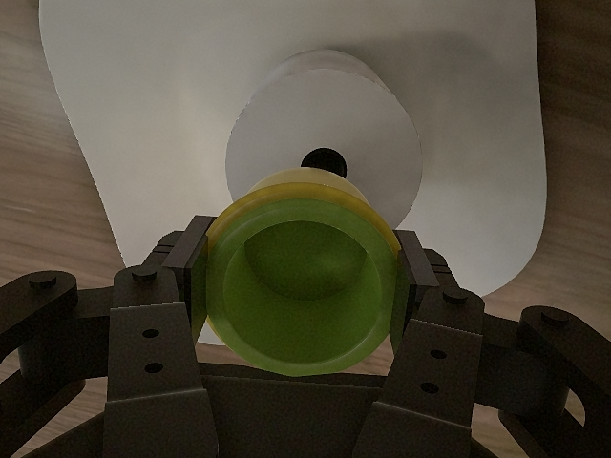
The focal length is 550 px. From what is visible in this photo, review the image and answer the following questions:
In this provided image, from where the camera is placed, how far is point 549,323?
0.344 feet

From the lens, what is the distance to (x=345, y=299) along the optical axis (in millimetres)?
169

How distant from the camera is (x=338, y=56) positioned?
0.227m

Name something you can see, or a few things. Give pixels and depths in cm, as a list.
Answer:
- yellow egg cup (294, 189): 13.2 cm
- green cup (326, 301): 17.4 cm

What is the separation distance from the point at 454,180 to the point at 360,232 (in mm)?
159

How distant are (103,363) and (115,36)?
184 millimetres

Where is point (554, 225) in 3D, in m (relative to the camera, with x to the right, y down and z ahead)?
(0.132, -0.002, 0.293)

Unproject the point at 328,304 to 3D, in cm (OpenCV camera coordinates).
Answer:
(0.7, 2.4, 17.1)

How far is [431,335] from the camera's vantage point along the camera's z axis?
3.50 inches

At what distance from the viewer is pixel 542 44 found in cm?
25.8

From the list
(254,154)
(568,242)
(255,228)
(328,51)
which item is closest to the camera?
(255,228)

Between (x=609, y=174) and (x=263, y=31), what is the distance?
7.39 inches

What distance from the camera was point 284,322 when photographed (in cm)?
16.3

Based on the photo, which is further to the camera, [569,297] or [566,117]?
[569,297]

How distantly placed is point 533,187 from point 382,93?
11.8 cm

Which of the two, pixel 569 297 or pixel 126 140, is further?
pixel 569 297

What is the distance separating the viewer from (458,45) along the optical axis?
25.1cm

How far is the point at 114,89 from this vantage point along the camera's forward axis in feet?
0.842
